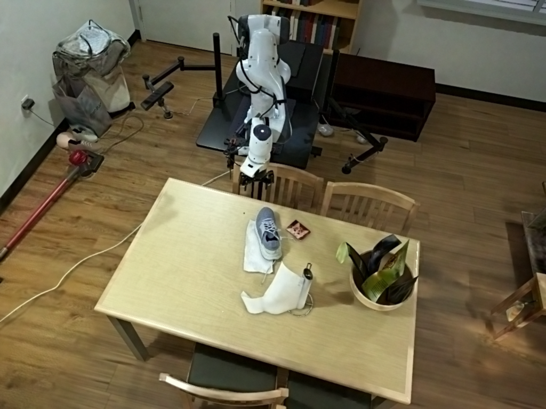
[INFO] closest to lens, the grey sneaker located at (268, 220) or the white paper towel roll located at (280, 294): The white paper towel roll
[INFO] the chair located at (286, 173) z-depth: 2.08 m
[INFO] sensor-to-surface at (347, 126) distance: 3.54 m
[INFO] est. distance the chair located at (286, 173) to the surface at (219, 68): 0.70 m
